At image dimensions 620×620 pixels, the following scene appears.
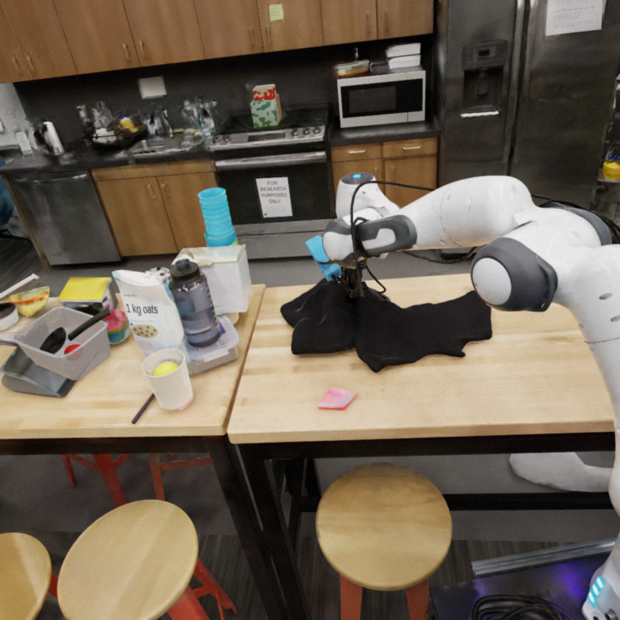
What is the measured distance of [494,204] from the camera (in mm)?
731

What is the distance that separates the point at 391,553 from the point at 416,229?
76.1 centimetres

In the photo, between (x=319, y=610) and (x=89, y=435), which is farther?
(x=319, y=610)

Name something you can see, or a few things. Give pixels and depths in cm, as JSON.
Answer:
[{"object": "white cup", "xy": [173, 398], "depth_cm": 116.3}, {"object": "stool", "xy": [395, 516], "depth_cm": 124.4}, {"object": "white food bag", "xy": [151, 304], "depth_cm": 117.2}]

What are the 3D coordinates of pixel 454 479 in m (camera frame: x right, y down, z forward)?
(0.601, 0.704, 2.122)

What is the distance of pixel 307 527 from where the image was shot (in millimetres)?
2014

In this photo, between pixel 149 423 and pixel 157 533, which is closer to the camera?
pixel 149 423

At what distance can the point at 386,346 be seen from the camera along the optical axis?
4.159 ft

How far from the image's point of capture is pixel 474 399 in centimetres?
110.4

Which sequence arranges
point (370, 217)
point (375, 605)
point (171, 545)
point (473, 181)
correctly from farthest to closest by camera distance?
point (375, 605) → point (171, 545) → point (370, 217) → point (473, 181)

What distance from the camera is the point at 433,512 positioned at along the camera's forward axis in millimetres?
1240

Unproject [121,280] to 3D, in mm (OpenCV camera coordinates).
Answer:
(-428, -68, 1159)

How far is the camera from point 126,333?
1.45 meters

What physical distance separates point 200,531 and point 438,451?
4.305 feet

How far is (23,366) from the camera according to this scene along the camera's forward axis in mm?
1405

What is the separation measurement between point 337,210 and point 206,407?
544 millimetres

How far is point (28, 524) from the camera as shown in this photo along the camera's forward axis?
2.17 metres
